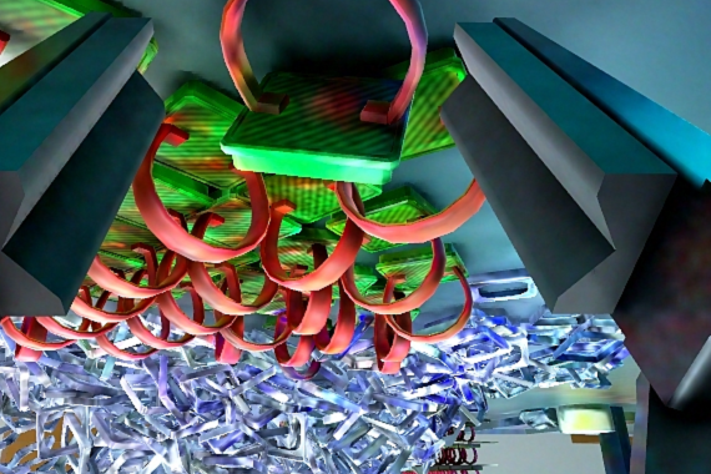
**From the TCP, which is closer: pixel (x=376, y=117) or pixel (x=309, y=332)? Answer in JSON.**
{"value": "pixel (x=376, y=117)"}

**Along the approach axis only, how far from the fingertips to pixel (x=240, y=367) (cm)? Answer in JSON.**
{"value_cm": 17}

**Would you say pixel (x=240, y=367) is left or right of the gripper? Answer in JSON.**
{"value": "left"}

